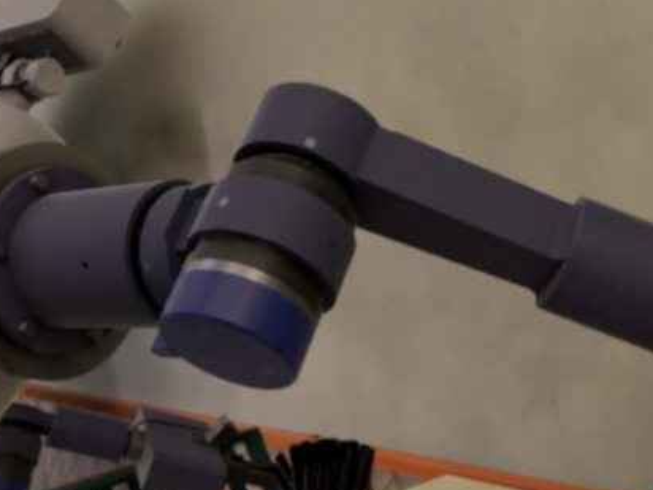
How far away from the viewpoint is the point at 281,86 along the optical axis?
2.273ft

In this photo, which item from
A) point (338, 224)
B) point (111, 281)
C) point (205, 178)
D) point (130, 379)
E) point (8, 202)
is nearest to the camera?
point (338, 224)

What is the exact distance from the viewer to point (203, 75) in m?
2.273

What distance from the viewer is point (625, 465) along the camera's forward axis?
63.19 inches

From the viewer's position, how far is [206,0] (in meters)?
2.224

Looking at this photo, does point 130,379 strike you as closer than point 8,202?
No

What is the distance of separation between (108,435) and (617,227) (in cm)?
73.0

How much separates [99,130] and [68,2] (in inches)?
65.77

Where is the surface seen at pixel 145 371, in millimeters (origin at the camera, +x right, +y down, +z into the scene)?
(-420, 293, 2657)

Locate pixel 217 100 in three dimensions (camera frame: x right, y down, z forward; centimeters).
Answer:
(-21.2, -28.1, 224.8)

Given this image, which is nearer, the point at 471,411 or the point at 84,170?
the point at 84,170

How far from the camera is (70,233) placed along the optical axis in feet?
2.373

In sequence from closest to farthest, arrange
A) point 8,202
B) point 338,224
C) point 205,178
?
point 338,224 → point 8,202 → point 205,178

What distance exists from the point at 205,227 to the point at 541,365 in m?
1.137

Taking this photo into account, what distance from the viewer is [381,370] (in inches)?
78.25

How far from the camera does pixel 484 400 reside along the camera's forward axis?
5.913 feet

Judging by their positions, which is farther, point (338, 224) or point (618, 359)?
point (618, 359)

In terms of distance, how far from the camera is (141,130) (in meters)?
2.495

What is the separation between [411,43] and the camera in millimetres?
1805

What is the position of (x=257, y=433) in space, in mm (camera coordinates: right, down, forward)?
(-121, 330, 2012)

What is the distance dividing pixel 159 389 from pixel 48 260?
75.60 inches

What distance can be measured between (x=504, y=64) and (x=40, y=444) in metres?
0.856

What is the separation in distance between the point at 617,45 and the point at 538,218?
2.929 feet
